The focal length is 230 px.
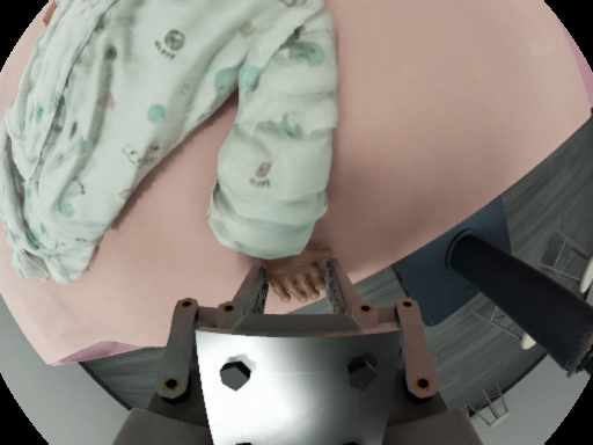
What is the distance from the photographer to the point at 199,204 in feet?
0.484

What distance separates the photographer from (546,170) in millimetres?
844

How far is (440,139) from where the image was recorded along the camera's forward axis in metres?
0.136

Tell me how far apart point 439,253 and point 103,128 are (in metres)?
0.867

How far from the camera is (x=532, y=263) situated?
1.024 metres

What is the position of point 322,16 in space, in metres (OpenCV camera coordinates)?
(0.014, -0.112, 0.089)

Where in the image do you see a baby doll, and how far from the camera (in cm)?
(102,75), 6.3 cm

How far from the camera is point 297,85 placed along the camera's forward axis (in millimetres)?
94

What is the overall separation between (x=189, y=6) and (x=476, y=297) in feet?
5.378

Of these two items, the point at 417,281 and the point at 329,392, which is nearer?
the point at 329,392

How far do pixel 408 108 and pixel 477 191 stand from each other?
0.298 feet

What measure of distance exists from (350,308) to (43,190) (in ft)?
0.660

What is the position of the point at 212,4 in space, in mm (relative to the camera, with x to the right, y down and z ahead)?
(-39, -101, 66)

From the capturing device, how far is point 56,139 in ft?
0.268

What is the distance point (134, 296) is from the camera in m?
0.169

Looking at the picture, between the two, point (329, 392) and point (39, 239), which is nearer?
point (329, 392)

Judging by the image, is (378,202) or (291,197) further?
(378,202)

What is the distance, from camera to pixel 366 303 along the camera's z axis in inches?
3.68
